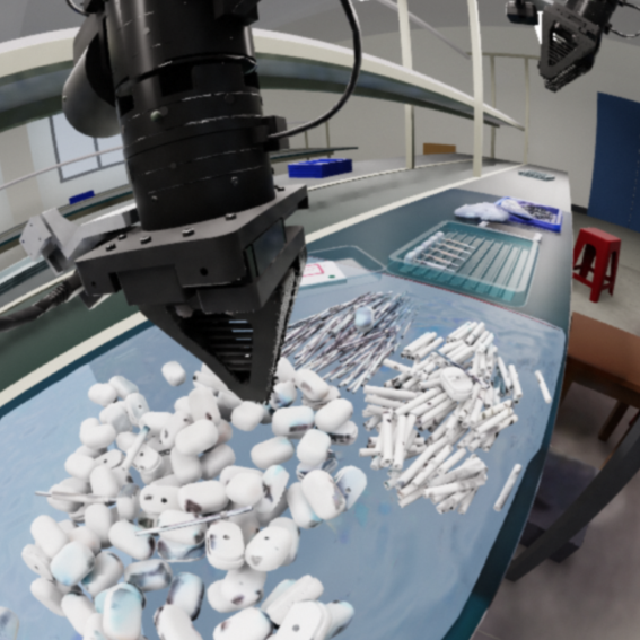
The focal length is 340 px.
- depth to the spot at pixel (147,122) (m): 0.087
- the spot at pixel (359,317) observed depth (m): 0.361
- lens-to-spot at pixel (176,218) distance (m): 0.104
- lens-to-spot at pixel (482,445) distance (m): 0.226
